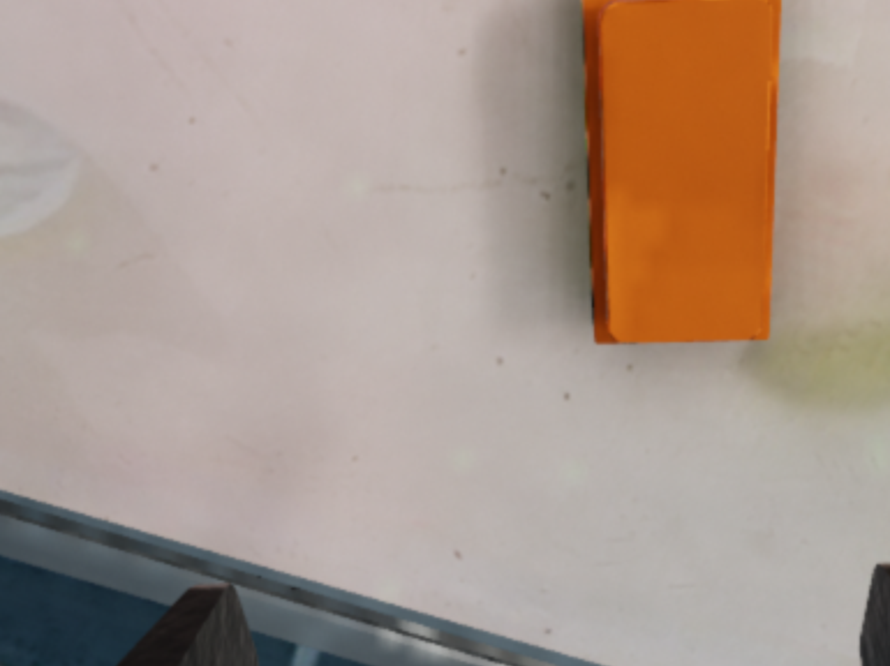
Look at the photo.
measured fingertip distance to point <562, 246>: 0.092 meters
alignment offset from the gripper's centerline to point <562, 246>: 0.006 meters right; 0.012 meters down
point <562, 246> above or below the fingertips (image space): above
